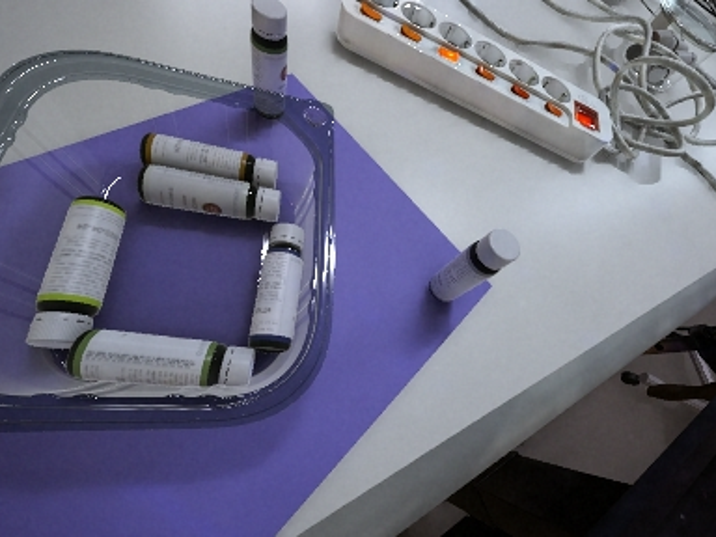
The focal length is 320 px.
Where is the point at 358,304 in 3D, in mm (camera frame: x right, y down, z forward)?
(2, 26, 226)

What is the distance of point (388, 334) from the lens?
222mm

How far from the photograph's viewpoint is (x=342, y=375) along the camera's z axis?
20.5 cm

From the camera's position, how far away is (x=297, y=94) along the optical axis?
0.29 m

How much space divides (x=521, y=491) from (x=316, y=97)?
500 millimetres

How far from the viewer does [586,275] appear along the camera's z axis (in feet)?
0.96

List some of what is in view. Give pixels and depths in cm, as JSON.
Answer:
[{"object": "yellow-green banded bottle", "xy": [99, 234], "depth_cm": 18.2}, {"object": "white power strip", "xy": [584, 131], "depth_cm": 31.8}, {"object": "power cord", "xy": [640, 92], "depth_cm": 40.1}]

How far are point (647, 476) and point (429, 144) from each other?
1.077ft

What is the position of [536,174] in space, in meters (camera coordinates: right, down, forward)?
(0.195, -0.101, 0.331)

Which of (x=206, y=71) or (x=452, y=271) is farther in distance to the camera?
(x=206, y=71)

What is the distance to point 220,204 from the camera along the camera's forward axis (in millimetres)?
208

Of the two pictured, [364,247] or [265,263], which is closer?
[265,263]

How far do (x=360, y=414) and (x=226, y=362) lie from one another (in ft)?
0.28

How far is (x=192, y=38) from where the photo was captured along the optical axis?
0.29 m

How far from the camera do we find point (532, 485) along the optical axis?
0.38m

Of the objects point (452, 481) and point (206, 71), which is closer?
point (452, 481)

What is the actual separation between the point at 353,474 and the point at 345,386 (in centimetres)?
4.8

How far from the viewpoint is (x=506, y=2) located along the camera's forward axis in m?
0.47
